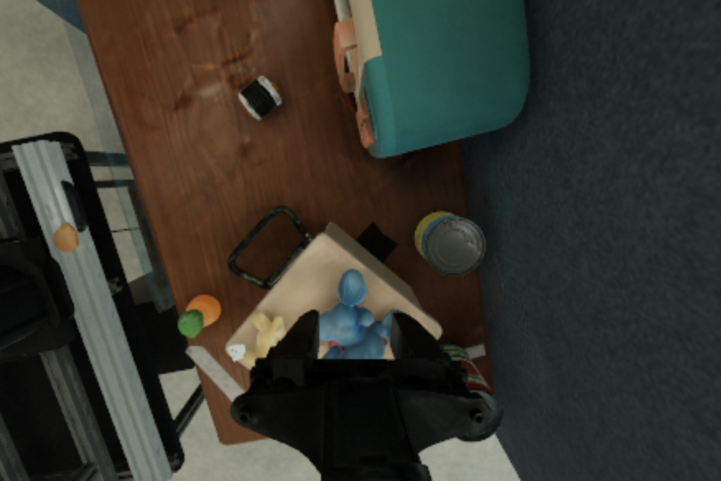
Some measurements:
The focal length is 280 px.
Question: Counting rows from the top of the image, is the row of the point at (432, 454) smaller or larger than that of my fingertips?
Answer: larger

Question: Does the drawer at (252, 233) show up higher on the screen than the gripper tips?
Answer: yes

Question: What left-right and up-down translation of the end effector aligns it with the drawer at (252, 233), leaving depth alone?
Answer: 0.110 m to the left, then 0.024 m up

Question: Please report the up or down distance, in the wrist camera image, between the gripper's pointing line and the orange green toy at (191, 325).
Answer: 0.083 m down

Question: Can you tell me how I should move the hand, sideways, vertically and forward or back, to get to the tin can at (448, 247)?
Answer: 0.102 m to the right, then 0.011 m up, then 0.126 m forward

